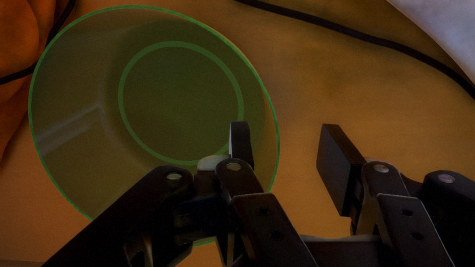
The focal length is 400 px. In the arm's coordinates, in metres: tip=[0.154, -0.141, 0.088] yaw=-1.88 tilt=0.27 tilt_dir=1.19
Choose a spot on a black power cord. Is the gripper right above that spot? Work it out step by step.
Black power cord: pixel (456, 79)
Going straight down, the gripper lands at: (290, 110)
Offset right in the image ≈ 0.075 m
Offset up in the image ≈ 0.026 m
Image right, in the arm's axes = (cos(yaw), sin(yaw)) = (cos(-1.88), sin(-1.88)) = (-0.304, -0.953)
Image up, in the arm's axes = (-sin(yaw), cos(yaw)) = (0.953, -0.304)
Move = offset right × image right + offset up × image up = 0.075 × (-0.304, -0.953) + 0.026 × (0.953, -0.304) = (0.002, -0.079) m
New position = tip + move = (0.154, -0.141) + (0.002, -0.079) = (0.156, -0.220) m
Length of the move = √(0.002² + (-0.079)²) = 0.079 m
Lined up (within 0.02 m)? 0.079 ≥ 0.02, so no
